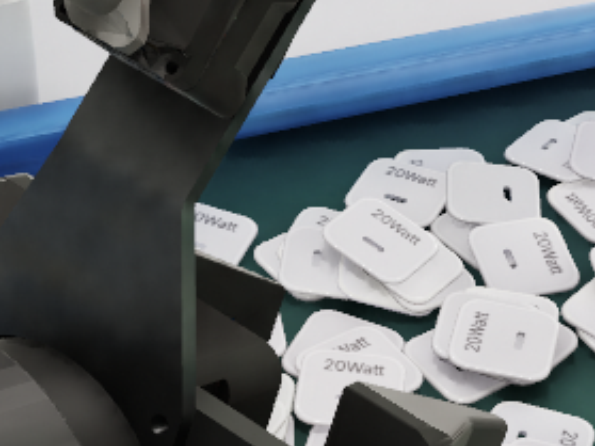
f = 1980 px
**Question:** What's the depth to the face plate at (478, 331), in metres?
**Answer:** 0.600 meters.

**Question:** Does the camera see pixel (105, 244) from a shorter distance than pixel (429, 26)? Answer yes or no.
**Answer:** Yes.

**Question:** Camera-to-pixel (527, 304) range, in metres?
**Answer:** 0.614 meters.

